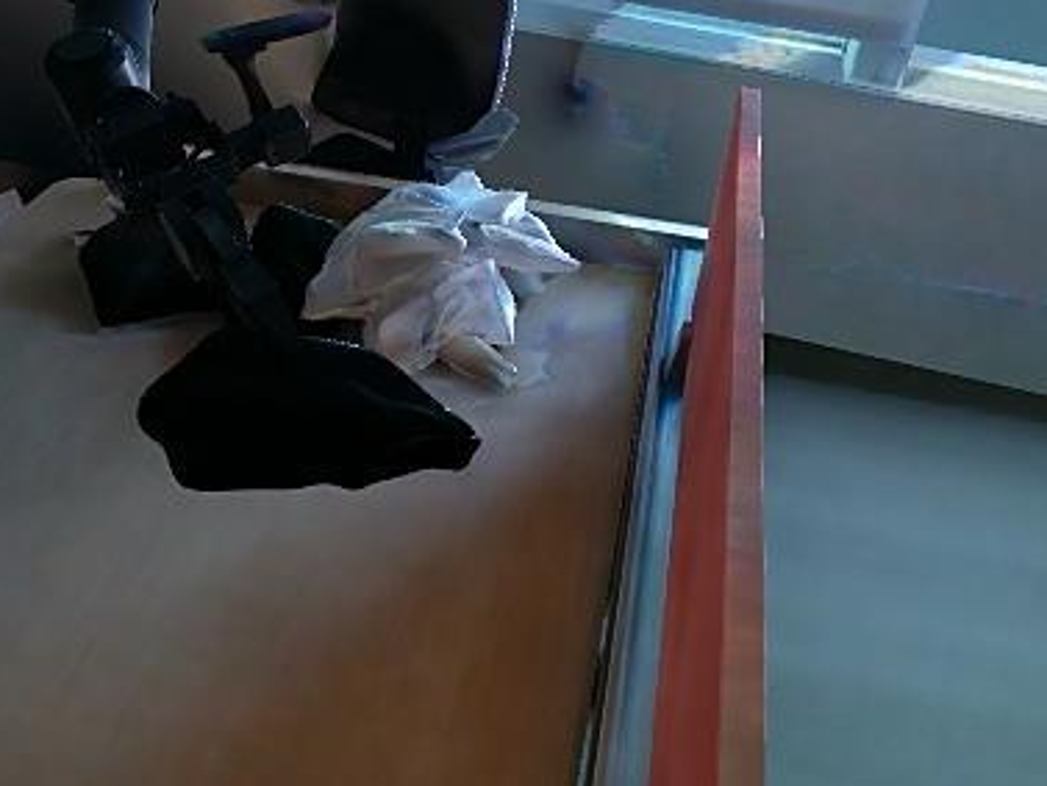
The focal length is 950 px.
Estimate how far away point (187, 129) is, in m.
0.863
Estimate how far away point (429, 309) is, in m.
1.176
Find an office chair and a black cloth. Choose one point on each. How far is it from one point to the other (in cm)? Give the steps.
Office chair: at (401, 37), depth ≈ 187.1 cm
Black cloth: at (206, 420), depth ≈ 73.5 cm
Difference across the image ≈ 56.6 cm
Depth difference = 187.1 − 73.5 = 113.6 cm
Total distance = √(difference across the image² + depth difference²) = √(56.6² + 113.6²) = 126.9 cm
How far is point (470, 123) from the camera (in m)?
1.827
